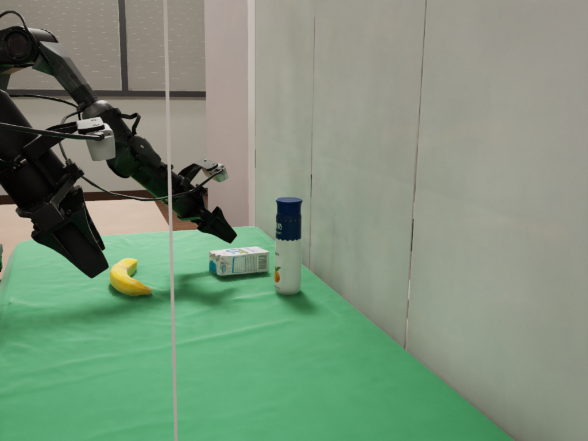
<question>Give the depth of the yellow banana located at (120,278) relative to the camera.</question>
<answer>44.4 inches</answer>
<question>Compare the depth of pixel (335,318) and pixel (212,11); which is closer to the camera?</question>
<answer>pixel (335,318)</answer>
<question>What is the distance between the camera and pixel (285,317)?</question>
<answer>41.1 inches</answer>
<question>Does pixel (380,238) appear closer to the camera than pixel (463,24) in this picture?</question>
<answer>no</answer>
<question>the camera and pixel (439,36) less than 60 inches apart?</question>
<answer>yes</answer>
